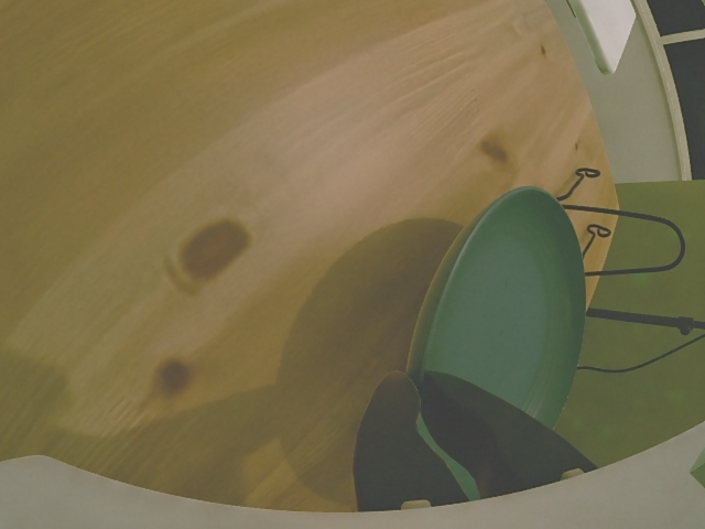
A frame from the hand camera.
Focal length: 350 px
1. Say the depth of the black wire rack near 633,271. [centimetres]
The depth is 23.3 centimetres.
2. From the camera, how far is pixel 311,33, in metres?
Around 0.157 metres.
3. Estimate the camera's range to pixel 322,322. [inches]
Close to 6.7 inches.
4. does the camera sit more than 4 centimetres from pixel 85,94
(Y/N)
Y.
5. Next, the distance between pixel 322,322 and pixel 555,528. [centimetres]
14.5 centimetres or so.
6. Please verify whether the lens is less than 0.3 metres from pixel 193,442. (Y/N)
Y.
